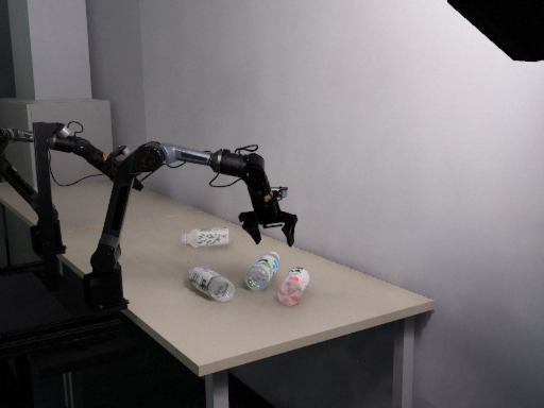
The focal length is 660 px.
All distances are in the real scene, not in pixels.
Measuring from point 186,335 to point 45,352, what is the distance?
36.6 cm

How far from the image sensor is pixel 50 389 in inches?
113.19

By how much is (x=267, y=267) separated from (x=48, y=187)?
65.4cm

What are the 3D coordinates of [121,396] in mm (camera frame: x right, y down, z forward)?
(-642, 823, 2801)

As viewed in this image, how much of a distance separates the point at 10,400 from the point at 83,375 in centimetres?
130.5

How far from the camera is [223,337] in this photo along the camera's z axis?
153.5 cm

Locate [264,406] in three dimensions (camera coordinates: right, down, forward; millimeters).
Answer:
(-32, 806, 2614)

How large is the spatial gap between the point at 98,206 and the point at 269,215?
5.100ft

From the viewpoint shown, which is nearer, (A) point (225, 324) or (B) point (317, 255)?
(A) point (225, 324)

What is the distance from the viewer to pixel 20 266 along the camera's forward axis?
2.16 m

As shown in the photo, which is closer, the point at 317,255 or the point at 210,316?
the point at 210,316

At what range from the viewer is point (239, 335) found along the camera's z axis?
5.071 feet

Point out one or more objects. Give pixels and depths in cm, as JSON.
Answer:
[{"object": "small bottle", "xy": [206, 235], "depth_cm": 228.7}]

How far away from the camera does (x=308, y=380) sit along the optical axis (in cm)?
233.5

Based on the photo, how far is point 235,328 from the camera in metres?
1.58

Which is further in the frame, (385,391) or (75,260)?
(75,260)

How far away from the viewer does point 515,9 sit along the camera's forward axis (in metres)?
0.81

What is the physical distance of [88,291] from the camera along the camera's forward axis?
1.64 metres
